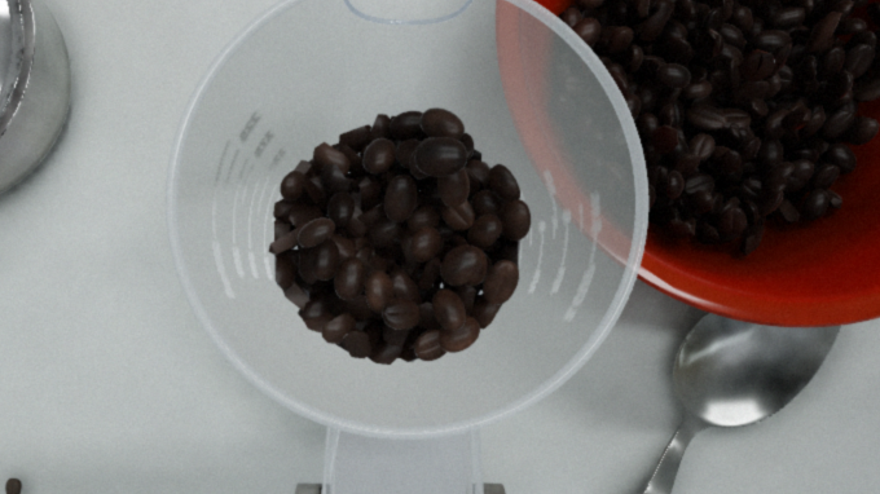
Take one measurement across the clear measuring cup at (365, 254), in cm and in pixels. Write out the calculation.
Physical size ≈ 8.2 cm
Opposite edges: (169, 157), (584, 364)
Size in pixels = sqrt((584 - 169)^2 + (364 - 157)^2) = 464 px
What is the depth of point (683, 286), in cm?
16.5
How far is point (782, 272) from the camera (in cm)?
19.3
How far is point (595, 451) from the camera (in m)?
0.219
